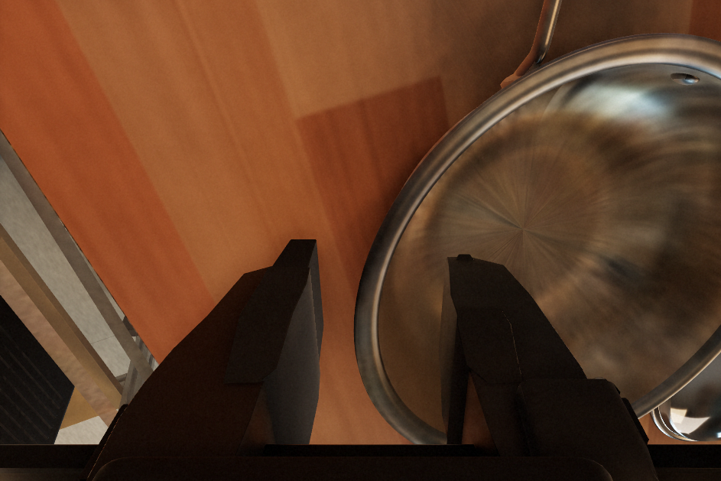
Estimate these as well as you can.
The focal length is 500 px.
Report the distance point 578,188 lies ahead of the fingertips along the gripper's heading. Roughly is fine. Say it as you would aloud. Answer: three centimetres
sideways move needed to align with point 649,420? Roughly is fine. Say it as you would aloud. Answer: right: ten centimetres
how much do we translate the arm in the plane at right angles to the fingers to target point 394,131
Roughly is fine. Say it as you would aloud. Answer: right: zero centimetres / up: three centimetres
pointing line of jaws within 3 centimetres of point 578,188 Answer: nope
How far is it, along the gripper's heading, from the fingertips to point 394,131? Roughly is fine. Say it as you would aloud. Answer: two centimetres
